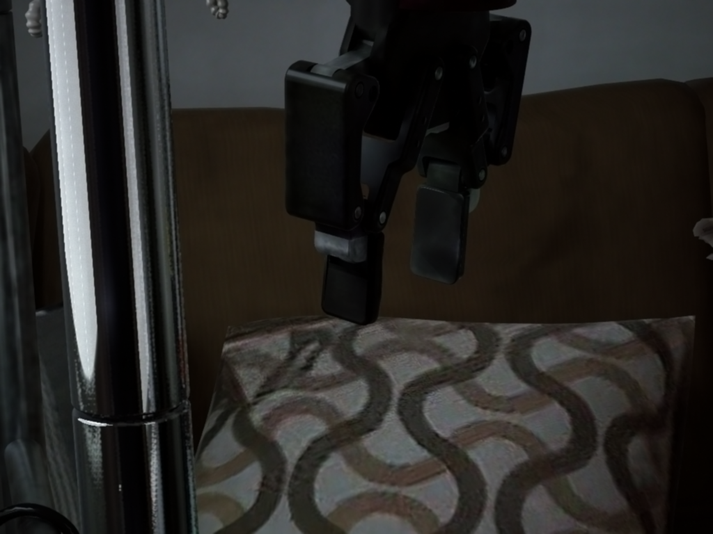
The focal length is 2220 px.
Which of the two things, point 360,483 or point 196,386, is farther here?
point 196,386

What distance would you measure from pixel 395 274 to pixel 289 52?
472mm

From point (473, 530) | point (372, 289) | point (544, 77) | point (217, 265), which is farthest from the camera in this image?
point (544, 77)

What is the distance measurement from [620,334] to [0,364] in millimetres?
976

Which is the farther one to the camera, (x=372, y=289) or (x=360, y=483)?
(x=360, y=483)

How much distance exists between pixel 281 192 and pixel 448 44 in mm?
1318

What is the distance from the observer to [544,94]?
226.0cm

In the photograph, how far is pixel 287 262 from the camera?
7.024 feet

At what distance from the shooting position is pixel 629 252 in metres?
2.214

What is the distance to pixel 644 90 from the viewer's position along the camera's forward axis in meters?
2.258

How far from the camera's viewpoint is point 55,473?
1893mm

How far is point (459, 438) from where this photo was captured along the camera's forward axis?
1.841 meters

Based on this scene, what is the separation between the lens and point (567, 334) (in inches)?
80.22

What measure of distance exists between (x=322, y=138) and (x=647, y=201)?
1.468 m

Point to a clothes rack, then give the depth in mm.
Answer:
[94, 92], 439 mm

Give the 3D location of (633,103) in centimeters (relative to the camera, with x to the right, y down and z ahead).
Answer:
(27.9, -16.6, 224.1)

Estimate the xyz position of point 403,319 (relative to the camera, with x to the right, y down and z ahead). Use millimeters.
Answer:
(43, 48, 2028)

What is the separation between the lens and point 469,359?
198.3 cm
